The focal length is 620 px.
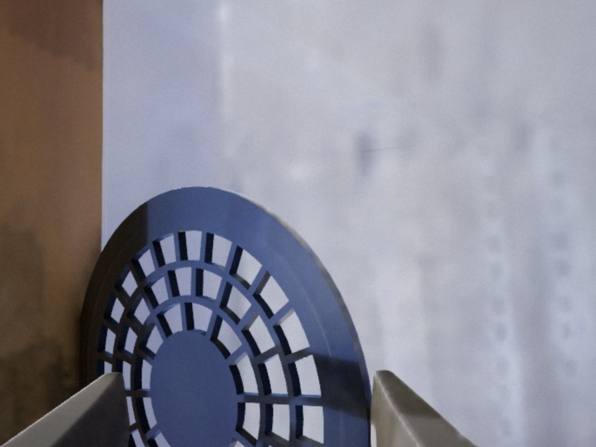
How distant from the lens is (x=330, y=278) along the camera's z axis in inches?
4.80

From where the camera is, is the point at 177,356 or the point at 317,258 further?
the point at 177,356

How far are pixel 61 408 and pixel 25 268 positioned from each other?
75 millimetres

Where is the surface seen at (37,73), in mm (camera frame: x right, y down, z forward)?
(-67, -39, 160)

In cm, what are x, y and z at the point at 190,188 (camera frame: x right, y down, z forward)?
(-2.5, -0.8, 14.6)

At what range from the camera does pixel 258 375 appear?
13.2 centimetres

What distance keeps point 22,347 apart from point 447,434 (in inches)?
4.57

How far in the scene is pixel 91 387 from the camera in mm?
100

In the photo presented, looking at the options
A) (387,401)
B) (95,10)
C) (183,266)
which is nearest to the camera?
(387,401)

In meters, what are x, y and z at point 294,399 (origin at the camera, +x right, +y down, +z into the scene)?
(-0.001, 0.036, 0.126)

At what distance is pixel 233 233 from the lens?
13.7cm

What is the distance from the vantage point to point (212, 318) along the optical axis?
0.14m

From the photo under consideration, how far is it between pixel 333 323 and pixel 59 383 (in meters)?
0.09

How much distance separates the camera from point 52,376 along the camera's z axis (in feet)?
0.54

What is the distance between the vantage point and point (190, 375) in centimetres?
14.6

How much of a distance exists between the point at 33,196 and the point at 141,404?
0.199 ft

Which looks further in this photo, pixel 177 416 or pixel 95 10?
pixel 95 10

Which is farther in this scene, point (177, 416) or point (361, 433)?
point (177, 416)

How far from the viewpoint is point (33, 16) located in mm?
158

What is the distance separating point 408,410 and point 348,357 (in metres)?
0.03

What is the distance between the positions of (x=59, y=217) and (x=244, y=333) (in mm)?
68

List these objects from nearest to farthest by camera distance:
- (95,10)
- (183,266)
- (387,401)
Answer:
(387,401), (183,266), (95,10)

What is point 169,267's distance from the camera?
15.1cm
